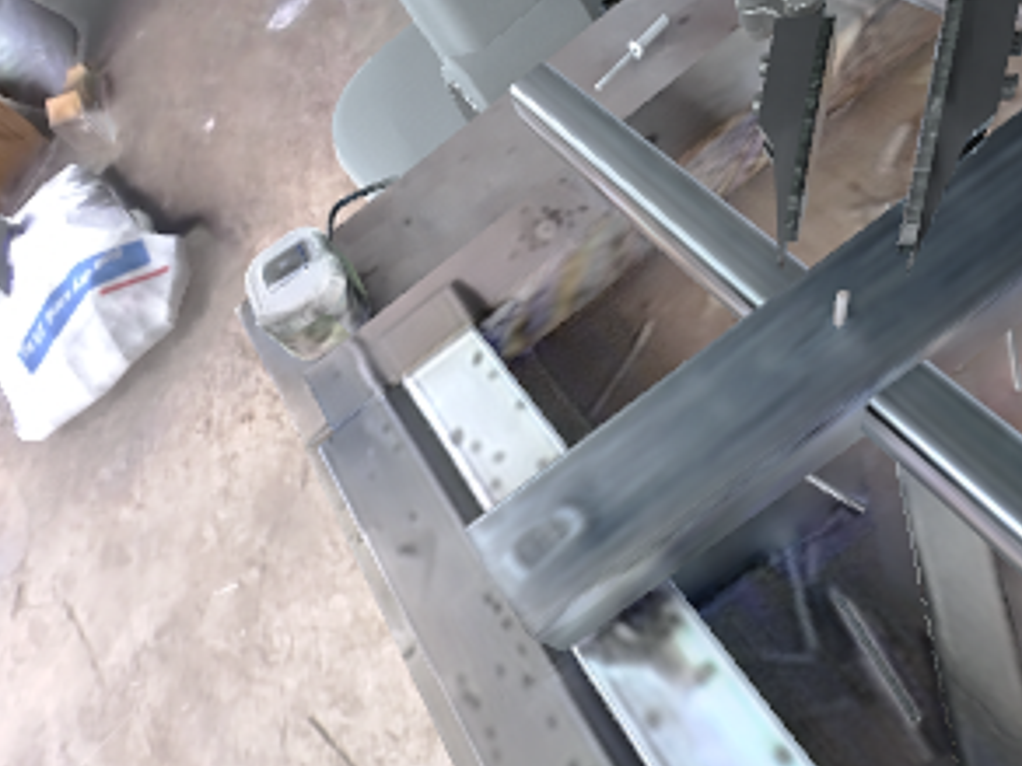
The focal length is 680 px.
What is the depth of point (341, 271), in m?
0.345
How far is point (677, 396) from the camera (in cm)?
19.6
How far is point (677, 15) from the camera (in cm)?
36.5
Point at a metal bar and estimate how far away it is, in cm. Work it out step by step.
Location: (558, 243)
Endpoints: (438, 265), (512, 360)
Apparent size = √((512 − 438)² + (360 − 265)²) = 120 px
True size ≈ 5.5 cm
Distance from the camera = focal length × true size ÷ apparent size = 680 × 5.5 ÷ 120 = 31.2 cm
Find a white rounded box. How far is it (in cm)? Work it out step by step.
Location: (302, 288)
Endpoints: (313, 228), (368, 310)
Apparent size = √((368 − 313)² + (310 − 228)²) = 99 px
True size ≈ 5.1 cm
Distance from the camera = focal length × true size ÷ apparent size = 680 × 5.1 ÷ 99 = 35.0 cm
